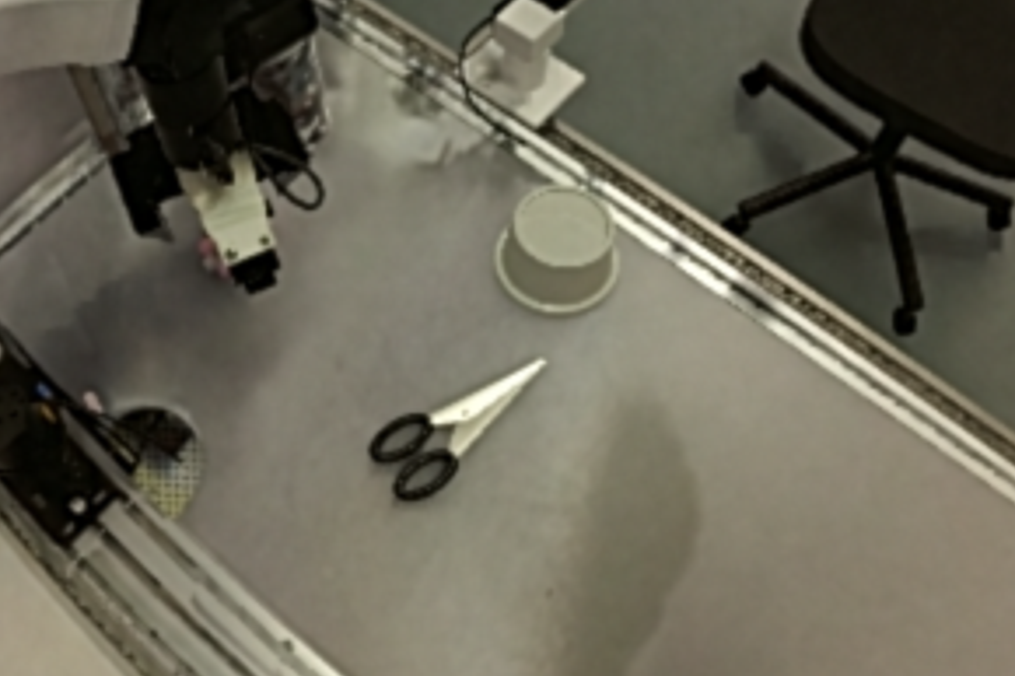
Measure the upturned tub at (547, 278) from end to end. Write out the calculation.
True size ≈ 10.7 cm
Edge pixels: (556, 185), (556, 317)
Size in pixels = 317 − 185 = 132 px
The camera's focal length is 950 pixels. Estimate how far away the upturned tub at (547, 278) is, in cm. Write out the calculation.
Depth = focal length × true size ÷ size in pixels = 950 × 10.7 ÷ 132 = 77.0 cm
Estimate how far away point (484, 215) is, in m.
0.83
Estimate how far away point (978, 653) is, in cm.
63.7
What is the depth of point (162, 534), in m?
0.66
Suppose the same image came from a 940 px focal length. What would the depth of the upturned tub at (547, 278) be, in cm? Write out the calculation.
Depth = focal length × true size ÷ size in pixels = 940 × 10.7 ÷ 132 = 76.2 cm
